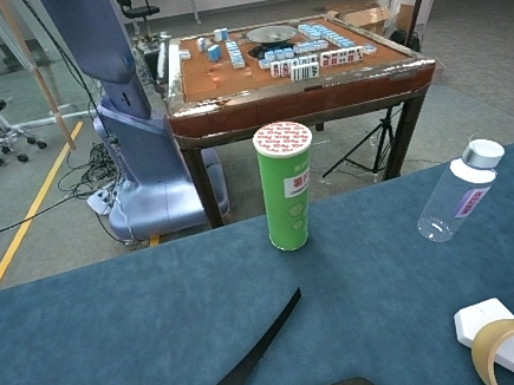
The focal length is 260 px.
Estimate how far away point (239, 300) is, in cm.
38.8
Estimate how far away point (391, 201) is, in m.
0.50
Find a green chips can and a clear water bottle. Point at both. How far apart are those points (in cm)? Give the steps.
Green chips can: pixel (293, 204), depth ≈ 35.9 cm
Clear water bottle: pixel (440, 209), depth ≈ 37.6 cm
Difference in the image plane ≈ 21.5 cm
Depth difference = 37.6 - 35.9 = 1.7 cm
Straight-line distance = √(difference in the image plane² + depth difference²) = √(21.5² + 1.7²) = 21.6 cm
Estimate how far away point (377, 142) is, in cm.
193.8
